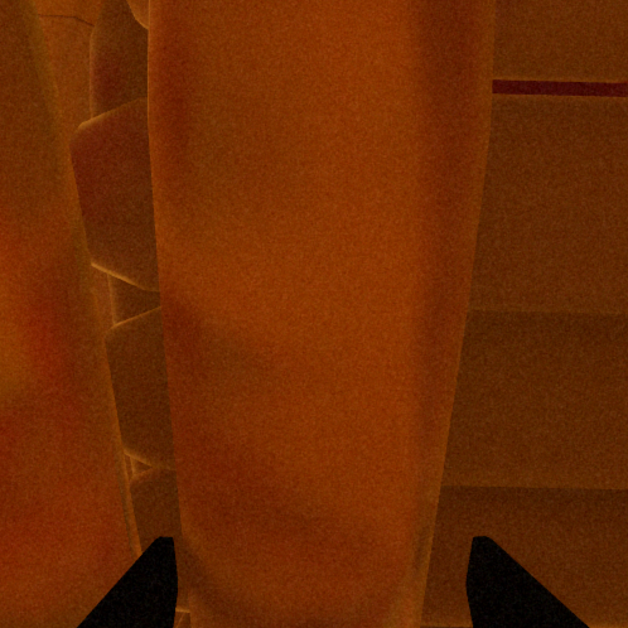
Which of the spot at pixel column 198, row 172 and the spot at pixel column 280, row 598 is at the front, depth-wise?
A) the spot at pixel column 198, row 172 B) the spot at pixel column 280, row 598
A)
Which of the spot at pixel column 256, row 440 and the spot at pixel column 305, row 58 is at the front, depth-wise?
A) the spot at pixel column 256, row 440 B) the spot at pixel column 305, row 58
B)
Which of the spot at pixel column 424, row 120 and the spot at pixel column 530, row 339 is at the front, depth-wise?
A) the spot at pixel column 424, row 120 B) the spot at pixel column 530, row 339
A)
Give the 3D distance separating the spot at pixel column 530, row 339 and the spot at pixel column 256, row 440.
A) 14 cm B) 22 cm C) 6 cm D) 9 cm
D)
